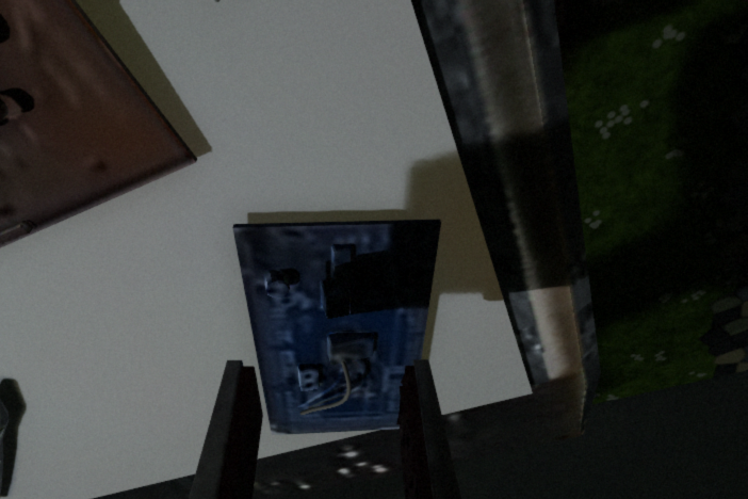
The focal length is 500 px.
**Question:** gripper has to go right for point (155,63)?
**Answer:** No

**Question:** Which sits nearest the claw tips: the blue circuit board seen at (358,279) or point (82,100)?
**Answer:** blue circuit board seen at (358,279)

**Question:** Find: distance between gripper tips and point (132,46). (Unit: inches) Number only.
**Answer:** 3.5

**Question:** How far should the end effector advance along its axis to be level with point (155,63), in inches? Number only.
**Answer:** 1.4

